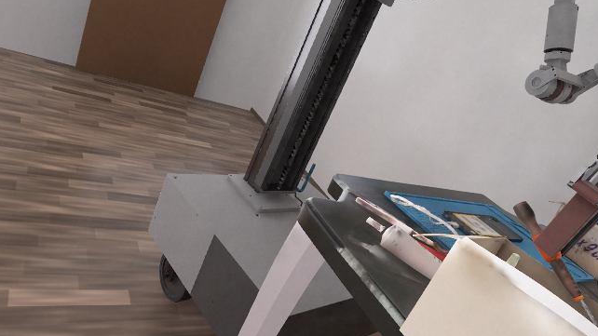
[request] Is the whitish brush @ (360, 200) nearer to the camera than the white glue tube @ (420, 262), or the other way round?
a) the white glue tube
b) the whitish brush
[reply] a
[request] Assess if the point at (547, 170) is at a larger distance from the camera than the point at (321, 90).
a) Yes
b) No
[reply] a
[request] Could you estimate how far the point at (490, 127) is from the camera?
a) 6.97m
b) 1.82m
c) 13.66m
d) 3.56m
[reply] b
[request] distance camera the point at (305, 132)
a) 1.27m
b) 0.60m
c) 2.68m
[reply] a
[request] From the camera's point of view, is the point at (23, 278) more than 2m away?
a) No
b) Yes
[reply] a
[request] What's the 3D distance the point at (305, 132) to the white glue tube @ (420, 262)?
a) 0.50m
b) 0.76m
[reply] b
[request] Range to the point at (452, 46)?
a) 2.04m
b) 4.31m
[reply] a
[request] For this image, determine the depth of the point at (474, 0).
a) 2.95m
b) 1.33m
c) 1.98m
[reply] c
